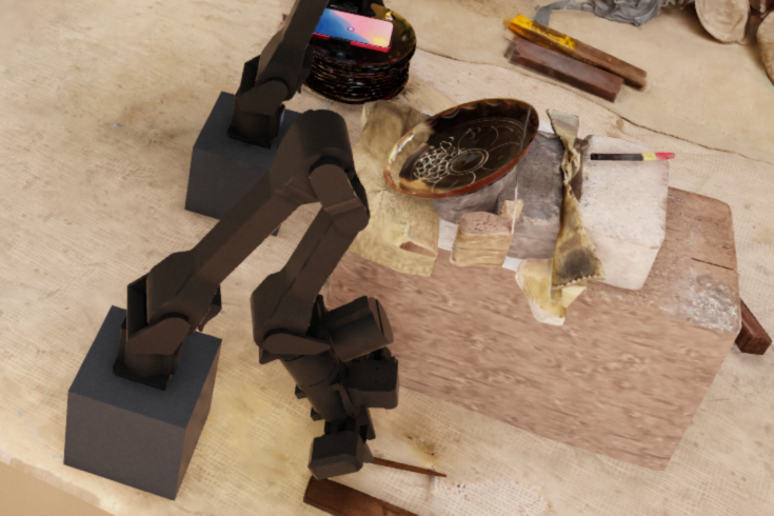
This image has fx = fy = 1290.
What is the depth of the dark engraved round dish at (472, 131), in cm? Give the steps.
True span ≈ 20.1 cm
Opposite edges: (386, 181), (539, 116)
Apparent span = √((539 - 386)² + (181 - 116)²) = 166 px
Depth = focal length × true span / apparent span = 1290 × 20.1 / 166 = 156.2 cm
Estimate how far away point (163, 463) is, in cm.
147.7
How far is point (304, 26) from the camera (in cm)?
170.1
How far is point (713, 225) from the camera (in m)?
1.625
